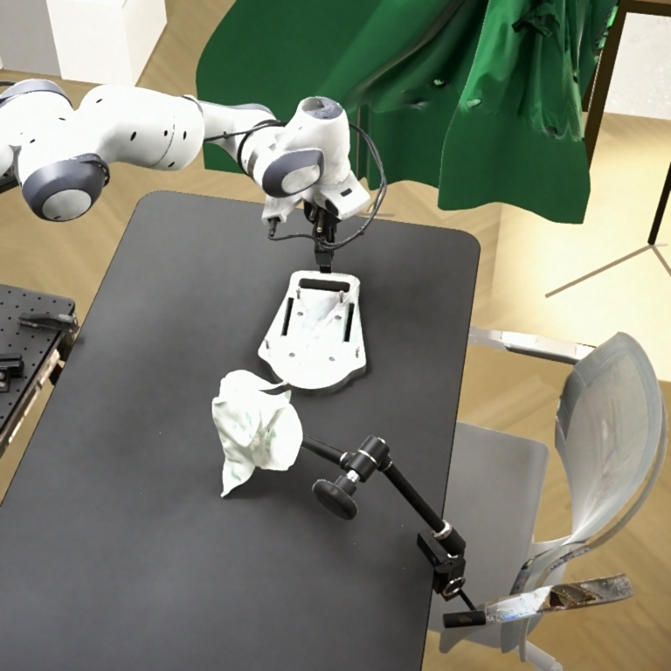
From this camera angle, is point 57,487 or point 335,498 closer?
point 335,498

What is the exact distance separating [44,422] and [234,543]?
15.97 inches

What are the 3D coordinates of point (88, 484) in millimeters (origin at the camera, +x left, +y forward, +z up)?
(397, 1802, -240)

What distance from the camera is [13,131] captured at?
1537 millimetres

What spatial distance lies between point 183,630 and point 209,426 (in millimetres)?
371

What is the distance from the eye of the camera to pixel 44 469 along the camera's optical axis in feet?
5.972

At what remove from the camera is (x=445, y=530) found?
1635mm

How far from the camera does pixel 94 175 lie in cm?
153.9

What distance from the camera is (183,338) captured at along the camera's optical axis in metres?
2.013

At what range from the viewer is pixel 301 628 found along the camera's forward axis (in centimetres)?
164.0

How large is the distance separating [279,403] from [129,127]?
45.2 centimetres

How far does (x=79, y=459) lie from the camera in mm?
1835

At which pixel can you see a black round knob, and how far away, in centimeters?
(328, 491), 151.4 centimeters

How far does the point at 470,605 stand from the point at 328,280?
673 millimetres

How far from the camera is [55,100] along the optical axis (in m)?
1.575

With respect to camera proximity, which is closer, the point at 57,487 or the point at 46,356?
the point at 57,487

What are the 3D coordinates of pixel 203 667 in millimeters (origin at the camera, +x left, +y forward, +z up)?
(189, 1597, -474)

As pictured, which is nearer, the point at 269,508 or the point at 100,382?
the point at 269,508
